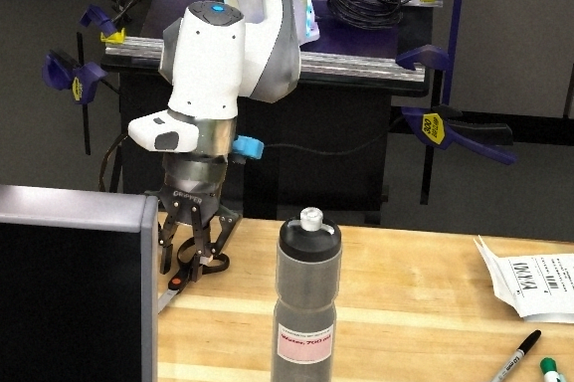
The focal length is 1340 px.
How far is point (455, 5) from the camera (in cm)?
245.4
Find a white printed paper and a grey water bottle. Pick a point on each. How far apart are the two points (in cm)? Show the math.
White printed paper: pixel (546, 282), depth ≈ 174.8 cm
Grey water bottle: pixel (306, 284), depth ≈ 145.2 cm
Difference in the image plane ≈ 33.9 cm
Depth difference = 174.8 - 145.2 = 29.6 cm
Straight-line distance = sqrt(difference in the image plane^2 + depth difference^2) = sqrt(33.9^2 + 29.6^2) = 45.0 cm
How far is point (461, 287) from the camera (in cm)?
175.5
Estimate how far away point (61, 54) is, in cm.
245.4
